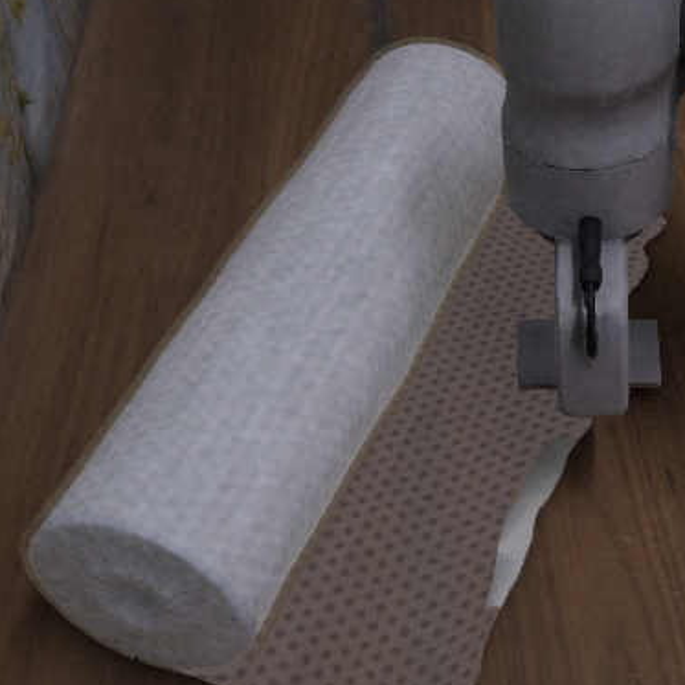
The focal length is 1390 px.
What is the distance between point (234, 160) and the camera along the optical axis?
102.5cm

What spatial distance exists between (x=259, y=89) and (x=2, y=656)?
1.721 feet

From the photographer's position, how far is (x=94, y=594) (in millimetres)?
673

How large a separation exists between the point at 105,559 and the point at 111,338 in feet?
0.882

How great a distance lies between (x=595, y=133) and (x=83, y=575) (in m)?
0.320

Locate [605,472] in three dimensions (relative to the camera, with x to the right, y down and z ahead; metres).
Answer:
(0.144, 0.072, 0.761)

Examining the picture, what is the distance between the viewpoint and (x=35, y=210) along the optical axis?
3.315 ft

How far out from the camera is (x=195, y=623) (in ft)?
2.161

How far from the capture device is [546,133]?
0.663 metres

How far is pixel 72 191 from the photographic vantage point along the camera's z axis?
1.021 meters

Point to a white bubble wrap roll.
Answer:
(177,518)

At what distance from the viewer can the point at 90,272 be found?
949 mm

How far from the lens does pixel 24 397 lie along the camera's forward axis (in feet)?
2.844

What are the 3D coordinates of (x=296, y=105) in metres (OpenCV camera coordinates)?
(-0.035, -0.182, 1.068)
